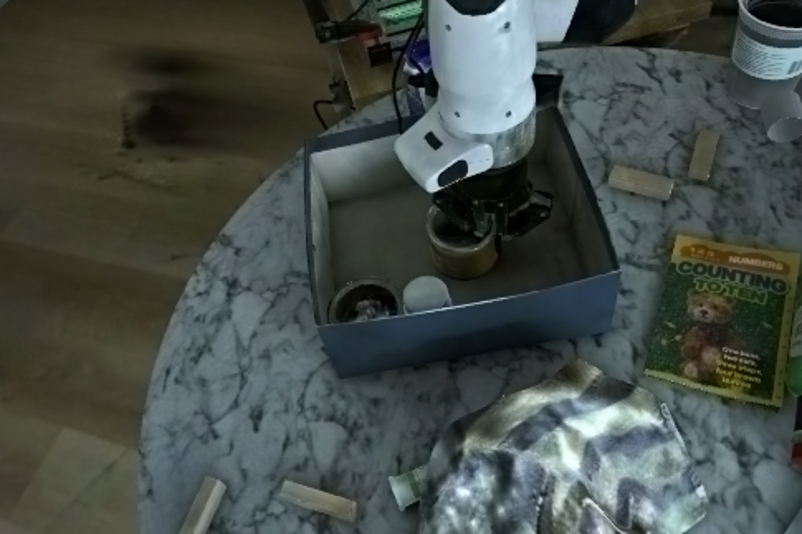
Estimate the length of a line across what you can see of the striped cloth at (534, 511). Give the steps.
Actual size ~ 26.7 cm
Edges: (418, 511), (705, 511)
Size in pixels = 705 - 418 = 287 px
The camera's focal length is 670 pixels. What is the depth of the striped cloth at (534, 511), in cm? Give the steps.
Distance = focal length * actual size / size in pixels = 670 * 26.7 / 287 = 62.3 cm
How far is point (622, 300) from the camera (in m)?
0.763
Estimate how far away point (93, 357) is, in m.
1.718
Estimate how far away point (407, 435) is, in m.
0.705
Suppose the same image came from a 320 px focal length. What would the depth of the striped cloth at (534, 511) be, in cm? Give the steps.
Distance = focal length * actual size / size in pixels = 320 * 26.7 / 287 = 29.8 cm
